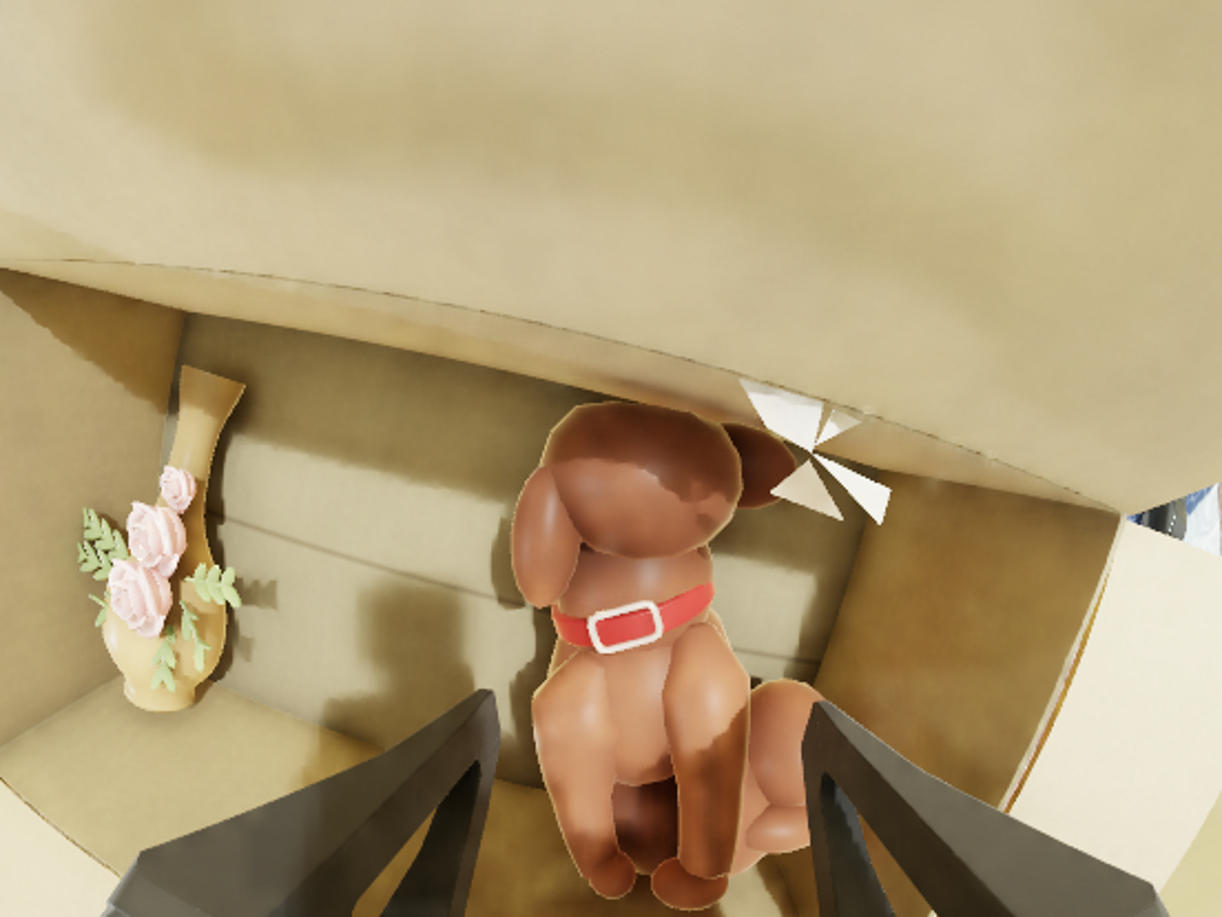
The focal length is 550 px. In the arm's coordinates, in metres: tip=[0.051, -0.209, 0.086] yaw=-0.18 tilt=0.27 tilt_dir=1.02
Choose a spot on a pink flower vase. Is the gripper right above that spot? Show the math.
Pink flower vase: pixel (169, 647)
Spot straight below the gripper: (645, 681)
Offset right in the image: about -0.147 m
Offset up in the image: about -0.009 m (as if seen from straight overhead; perspective puts the point's pixel above the landing spot)
Image right, in the arm's axes = (cos(yaw), sin(yaw)) = (cos(-0.18), sin(-0.18)) = (0.984, -0.179)
Image up, in the arm's axes = (-sin(yaw), cos(yaw)) = (0.179, 0.984)
Move = offset right * image right + offset up * image up = -0.147 * (0.984, -0.179) + (-0.009) * (0.179, 0.984) = (-0.146, 0.017) m
New position = tip + move = (0.051, -0.209) + (-0.146, 0.017) = (-0.095, -0.192) m
Length of the move = sqrt((-0.146)^2 + 0.017^2) = 0.147 m
Lined up (within 0.02 m)? 0.147 >= 0.02, so no
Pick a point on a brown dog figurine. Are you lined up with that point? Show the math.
Brown dog figurine: pixel (601, 539)
Spot straight below the gripper: (645, 681)
Offset right in the image: about -0.010 m
Offset up in the image: about 0.034 m
Image right, in the arm's axes = (cos(yaw), sin(yaw)) = (cos(-0.18), sin(-0.18)) = (0.984, -0.179)
Image up, in the arm's axes = (-sin(yaw), cos(yaw)) = (0.179, 0.984)
Move = offset right * image right + offset up * image up = -0.010 * (0.984, -0.179) + 0.034 * (0.179, 0.984) = (-0.004, 0.035) m
New position = tip + move = (0.051, -0.209) + (-0.004, 0.035) = (0.047, -0.174) m
Length of the move = sqrt((-0.004)^2 + 0.035^2) = 0.035 m
Lined up (within 0.02 m)? 0.035 >= 0.02, so no
